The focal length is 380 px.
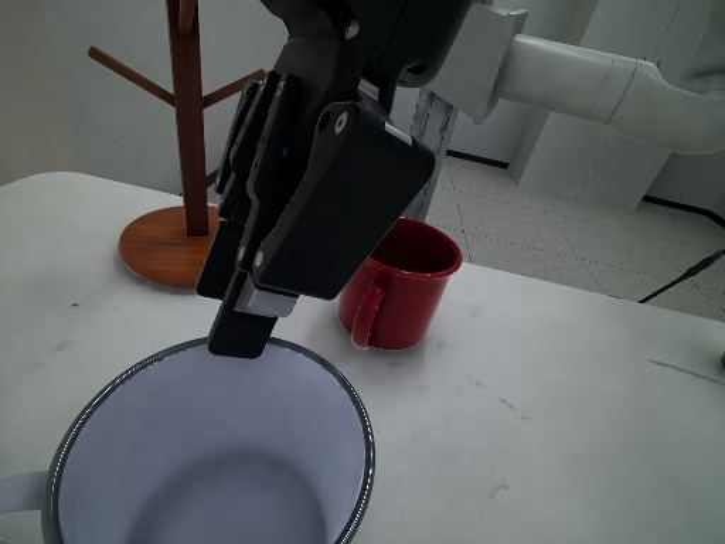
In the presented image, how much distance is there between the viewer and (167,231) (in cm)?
38.7

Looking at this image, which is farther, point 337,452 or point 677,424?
point 677,424

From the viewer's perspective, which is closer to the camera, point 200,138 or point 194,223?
point 200,138

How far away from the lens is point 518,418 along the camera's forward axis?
0.299 metres

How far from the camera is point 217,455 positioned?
219 millimetres

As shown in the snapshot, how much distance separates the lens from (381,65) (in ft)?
0.371

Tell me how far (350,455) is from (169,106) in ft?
5.195

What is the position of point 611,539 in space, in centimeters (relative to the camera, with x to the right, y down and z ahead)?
(15.4, 16.5, 23.5)

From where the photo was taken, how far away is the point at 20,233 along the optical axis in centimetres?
37.0

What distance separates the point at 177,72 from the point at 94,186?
25.7 cm

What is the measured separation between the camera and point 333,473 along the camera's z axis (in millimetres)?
184

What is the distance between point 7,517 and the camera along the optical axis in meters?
0.186

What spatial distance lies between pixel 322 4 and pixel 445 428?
10.43 inches

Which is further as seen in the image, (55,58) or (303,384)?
(55,58)

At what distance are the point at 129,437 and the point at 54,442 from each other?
103 millimetres

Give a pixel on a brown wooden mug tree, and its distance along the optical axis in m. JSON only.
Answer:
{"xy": [156, 238], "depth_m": 0.373}

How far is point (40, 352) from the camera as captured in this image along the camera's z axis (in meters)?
0.266

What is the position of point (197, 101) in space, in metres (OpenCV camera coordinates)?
(-0.140, -0.145, 0.322)
